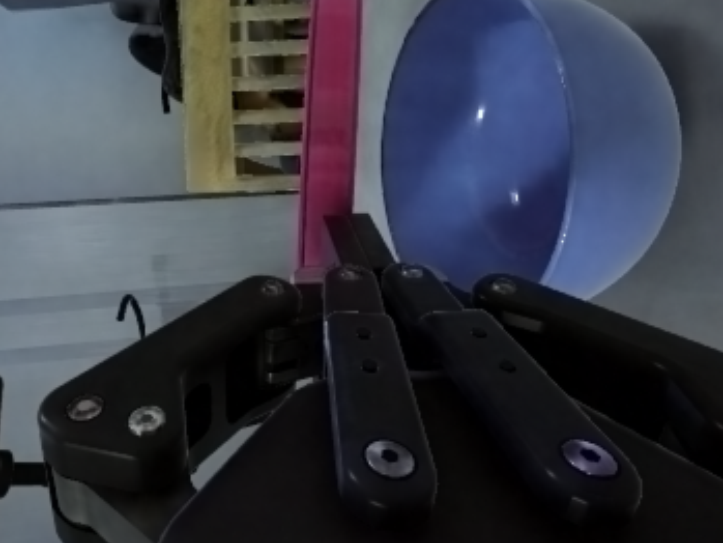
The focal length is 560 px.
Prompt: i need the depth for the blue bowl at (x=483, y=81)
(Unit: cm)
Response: 30.1 centimeters.

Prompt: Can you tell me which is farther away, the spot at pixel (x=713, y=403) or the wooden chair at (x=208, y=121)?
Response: The wooden chair at (x=208, y=121).

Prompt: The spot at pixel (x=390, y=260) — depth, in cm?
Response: 14.2 centimeters.

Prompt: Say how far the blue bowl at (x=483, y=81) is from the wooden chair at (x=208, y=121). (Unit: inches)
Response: 33.0 inches.

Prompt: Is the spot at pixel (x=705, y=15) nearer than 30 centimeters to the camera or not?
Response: Yes.

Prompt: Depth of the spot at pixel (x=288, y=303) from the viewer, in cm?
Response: 11.5 centimeters.

